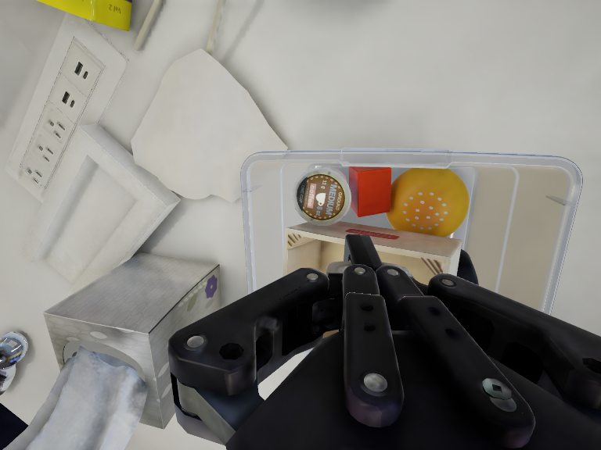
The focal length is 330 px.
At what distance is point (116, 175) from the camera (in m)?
0.35

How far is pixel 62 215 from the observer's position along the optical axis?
400 mm

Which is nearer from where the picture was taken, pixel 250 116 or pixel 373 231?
pixel 373 231

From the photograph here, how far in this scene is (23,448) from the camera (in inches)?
9.43

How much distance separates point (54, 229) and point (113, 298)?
17.0cm

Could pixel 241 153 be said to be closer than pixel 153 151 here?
Yes

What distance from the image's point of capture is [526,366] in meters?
0.11

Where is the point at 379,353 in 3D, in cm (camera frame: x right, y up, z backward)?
(1.8, -3.0, -7.7)

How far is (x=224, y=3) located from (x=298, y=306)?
0.856 feet

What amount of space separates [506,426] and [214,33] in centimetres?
31.6

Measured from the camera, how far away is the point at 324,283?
11.5cm

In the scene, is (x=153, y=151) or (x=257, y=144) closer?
(x=257, y=144)

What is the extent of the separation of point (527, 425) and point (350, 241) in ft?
0.32

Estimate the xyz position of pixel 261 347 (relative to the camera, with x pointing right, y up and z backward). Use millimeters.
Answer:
(-13, -40, -107)

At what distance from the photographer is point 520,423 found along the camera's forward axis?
6.2cm

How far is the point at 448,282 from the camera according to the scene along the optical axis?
4.59 inches

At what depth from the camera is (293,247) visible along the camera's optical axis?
284 millimetres
